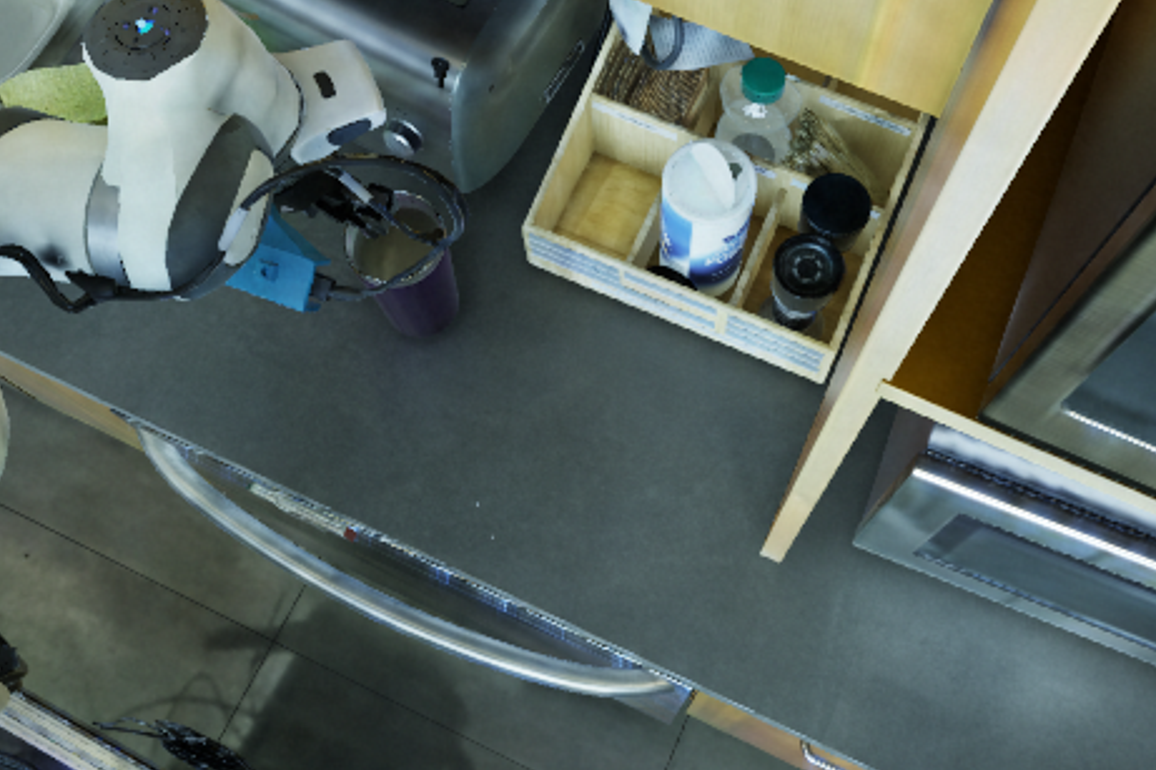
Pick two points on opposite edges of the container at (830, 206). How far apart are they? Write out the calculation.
True span ≈ 5.7 cm
Opposite edges: (805, 192), (864, 225)
Span in the image = √((864 − 805)² + (225 − 192)²) = 68 px
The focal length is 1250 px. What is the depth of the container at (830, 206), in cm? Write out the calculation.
Depth = focal length × true span ÷ span in the image = 1250 × 5.7 ÷ 68 = 104.8 cm
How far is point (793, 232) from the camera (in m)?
1.20
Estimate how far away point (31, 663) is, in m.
1.83
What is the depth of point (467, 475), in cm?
110.7
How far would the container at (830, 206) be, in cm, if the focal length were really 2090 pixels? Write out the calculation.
Depth = focal length × true span ÷ span in the image = 2090 × 5.7 ÷ 68 = 175.2 cm
